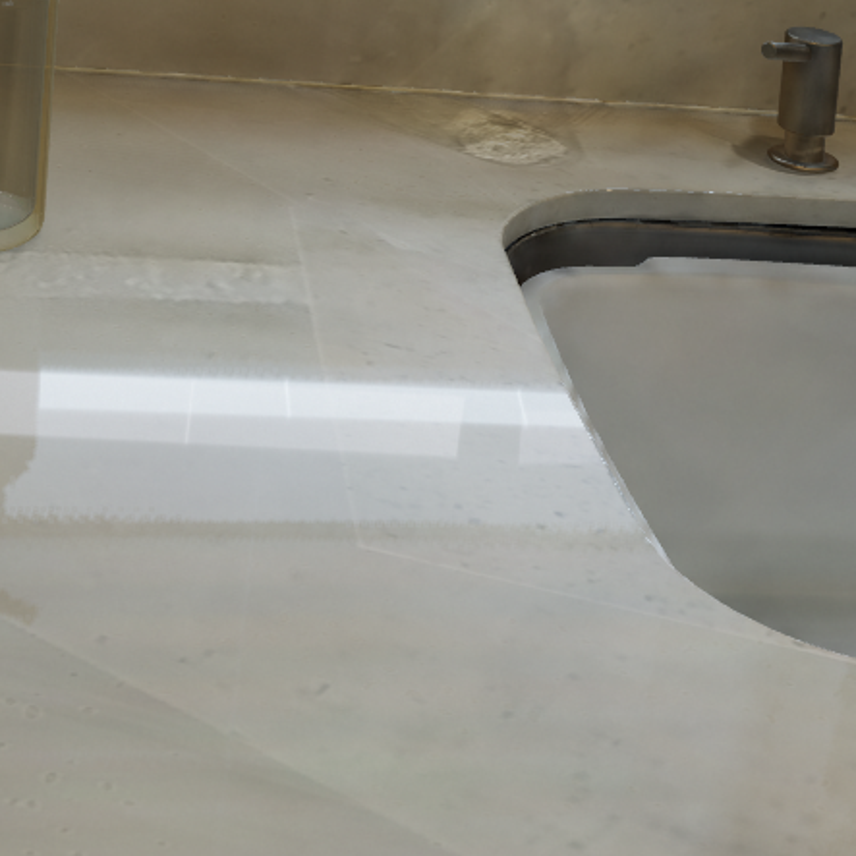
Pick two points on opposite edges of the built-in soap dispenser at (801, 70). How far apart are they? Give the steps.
Real size ~ 5.7 cm
Opposite edges: (801, 27), (801, 133)
Size in pixels = 133 - 27 = 106 px
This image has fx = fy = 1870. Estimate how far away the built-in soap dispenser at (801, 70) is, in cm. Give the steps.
Depth = focal length * real size / size in pixels = 1870 * 5.7 / 106 = 100.6 cm
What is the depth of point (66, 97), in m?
1.00
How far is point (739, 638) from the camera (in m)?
0.60
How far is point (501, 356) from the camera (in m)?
0.77
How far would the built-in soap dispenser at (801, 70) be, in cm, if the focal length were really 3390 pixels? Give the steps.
Depth = focal length * real size / size in pixels = 3390 * 5.7 / 106 = 182.3 cm
